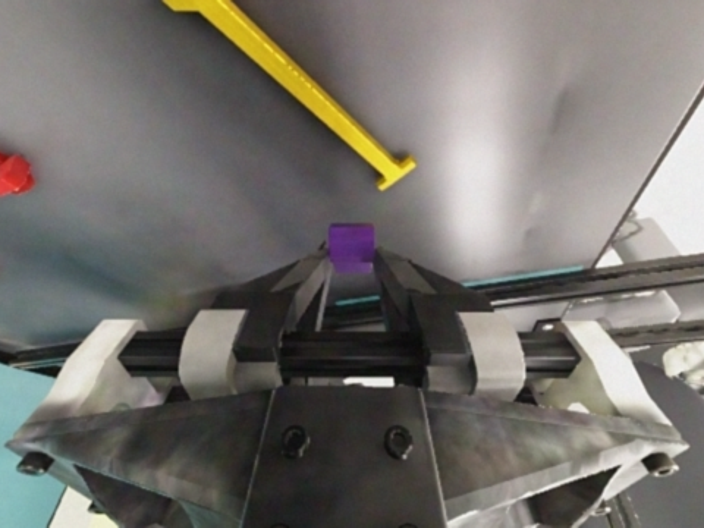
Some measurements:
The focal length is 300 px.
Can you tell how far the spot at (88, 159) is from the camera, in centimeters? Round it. 17 cm
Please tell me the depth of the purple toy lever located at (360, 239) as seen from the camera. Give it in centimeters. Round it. 14 cm
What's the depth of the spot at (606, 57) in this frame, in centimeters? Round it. 12 cm
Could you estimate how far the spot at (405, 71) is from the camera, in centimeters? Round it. 13 cm
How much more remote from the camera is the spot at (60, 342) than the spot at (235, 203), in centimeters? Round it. 21 cm
